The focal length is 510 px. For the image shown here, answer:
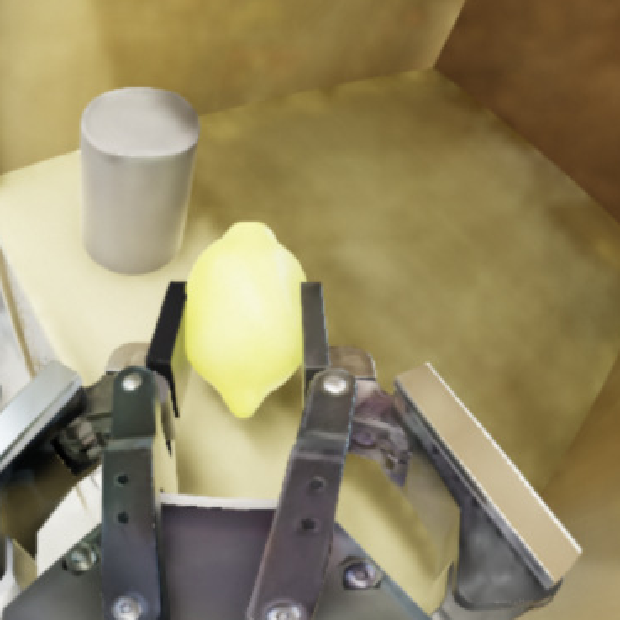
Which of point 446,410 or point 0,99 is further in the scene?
point 0,99

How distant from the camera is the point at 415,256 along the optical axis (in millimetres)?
253

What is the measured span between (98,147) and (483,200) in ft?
0.782

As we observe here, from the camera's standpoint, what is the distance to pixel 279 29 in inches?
9.92

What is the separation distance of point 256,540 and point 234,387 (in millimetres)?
58

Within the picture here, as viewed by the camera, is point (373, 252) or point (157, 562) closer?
point (157, 562)

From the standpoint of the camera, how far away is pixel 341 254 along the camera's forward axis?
0.780ft

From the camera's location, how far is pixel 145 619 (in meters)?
0.071

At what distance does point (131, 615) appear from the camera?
0.230 feet

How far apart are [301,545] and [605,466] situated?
132 mm

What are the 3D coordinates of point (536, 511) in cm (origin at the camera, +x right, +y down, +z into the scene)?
(4.4, 4.0, 8.7)

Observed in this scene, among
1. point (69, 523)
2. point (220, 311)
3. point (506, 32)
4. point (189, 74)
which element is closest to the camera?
point (220, 311)

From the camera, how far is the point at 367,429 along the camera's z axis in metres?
0.119

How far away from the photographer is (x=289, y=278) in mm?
144

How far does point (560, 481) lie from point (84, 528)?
0.801 metres

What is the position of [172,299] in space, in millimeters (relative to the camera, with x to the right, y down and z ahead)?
(-39, -2, 142)

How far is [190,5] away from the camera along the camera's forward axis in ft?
0.655
